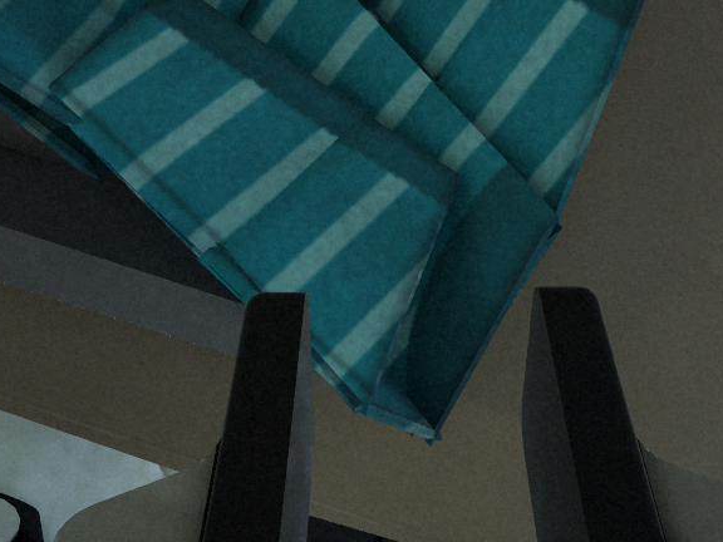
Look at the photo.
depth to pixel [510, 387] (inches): 17.5
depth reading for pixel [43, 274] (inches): 14.3
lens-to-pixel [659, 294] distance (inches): 16.4
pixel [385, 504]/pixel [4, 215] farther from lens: pixel [385, 504]
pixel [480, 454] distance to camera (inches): 18.2
